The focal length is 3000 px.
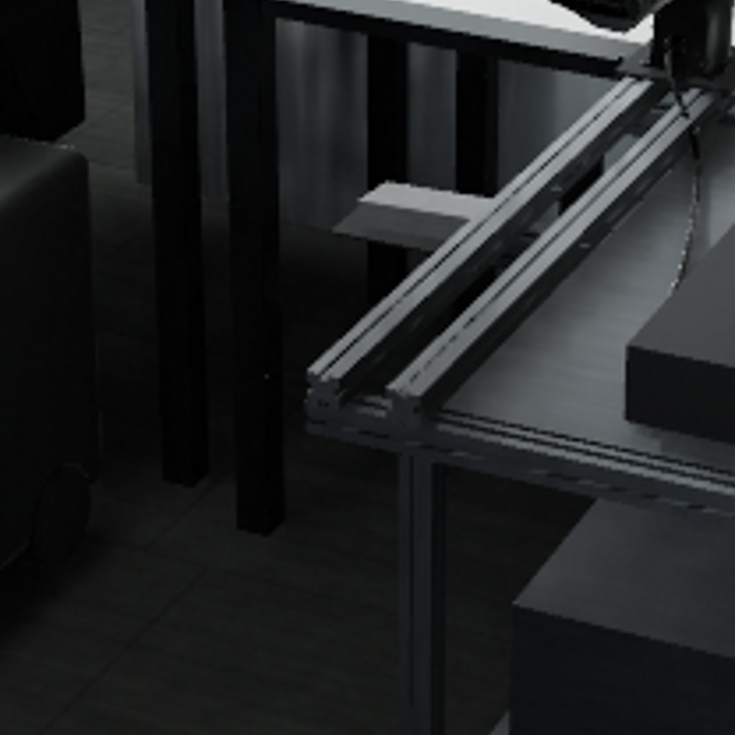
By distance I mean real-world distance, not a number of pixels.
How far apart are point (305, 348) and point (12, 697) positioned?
911 mm

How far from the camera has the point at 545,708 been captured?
2601 millimetres

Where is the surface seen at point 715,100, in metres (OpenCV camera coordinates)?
(0.348, -0.267, 2.981)

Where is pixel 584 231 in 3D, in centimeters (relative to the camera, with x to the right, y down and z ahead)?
(19.6, -12.3, 270.3)

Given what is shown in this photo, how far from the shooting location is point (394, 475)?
3842mm

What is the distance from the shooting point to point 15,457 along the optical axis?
3505 millimetres

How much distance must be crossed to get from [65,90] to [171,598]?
0.615 metres

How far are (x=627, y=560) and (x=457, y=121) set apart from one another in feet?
5.000

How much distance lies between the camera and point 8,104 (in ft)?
11.480

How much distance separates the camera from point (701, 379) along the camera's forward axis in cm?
238.2

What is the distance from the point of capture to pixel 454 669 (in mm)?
3442

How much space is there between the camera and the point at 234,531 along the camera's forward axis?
372.0cm

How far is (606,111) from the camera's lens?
2962mm

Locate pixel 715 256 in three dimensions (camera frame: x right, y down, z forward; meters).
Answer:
(0.297, -0.095, 2.546)

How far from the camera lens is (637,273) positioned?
105.52 inches

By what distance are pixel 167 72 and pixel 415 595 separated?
3.955 feet
